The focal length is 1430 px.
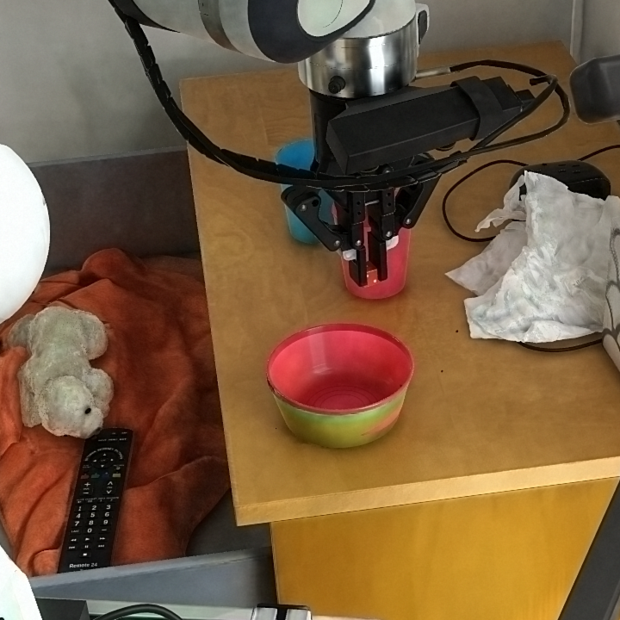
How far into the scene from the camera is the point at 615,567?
1.769 feet

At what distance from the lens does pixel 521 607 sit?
1.207 meters

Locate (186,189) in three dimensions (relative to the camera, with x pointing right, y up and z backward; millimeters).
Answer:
(-155, 152, -1806)

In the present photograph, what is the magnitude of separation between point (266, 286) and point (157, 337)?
13.30 inches

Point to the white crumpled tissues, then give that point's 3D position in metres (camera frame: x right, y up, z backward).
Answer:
(562, 266), at (0.228, 0.039, -1.291)

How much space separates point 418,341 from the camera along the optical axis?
1283 millimetres

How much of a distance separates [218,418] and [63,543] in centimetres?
25.3

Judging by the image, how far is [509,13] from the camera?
73.42 inches

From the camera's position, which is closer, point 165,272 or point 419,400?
point 419,400

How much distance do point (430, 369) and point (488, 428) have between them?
95 mm

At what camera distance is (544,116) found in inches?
64.53

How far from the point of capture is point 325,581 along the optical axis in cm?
116.4

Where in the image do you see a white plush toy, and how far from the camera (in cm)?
(56, 350), 150.7 cm

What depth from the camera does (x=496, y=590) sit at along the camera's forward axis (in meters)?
1.193

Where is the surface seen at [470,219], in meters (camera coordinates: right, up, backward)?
(0.163, 0.092, -1.457)

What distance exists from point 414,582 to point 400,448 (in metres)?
0.115

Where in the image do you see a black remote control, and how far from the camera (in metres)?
(102,529), 1.375 metres

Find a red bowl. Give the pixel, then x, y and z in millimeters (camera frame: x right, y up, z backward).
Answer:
(313, 375), at (3, -57, -1232)

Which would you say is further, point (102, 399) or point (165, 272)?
point (165, 272)

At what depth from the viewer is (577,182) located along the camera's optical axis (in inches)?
55.80

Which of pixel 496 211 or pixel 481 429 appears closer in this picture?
pixel 481 429
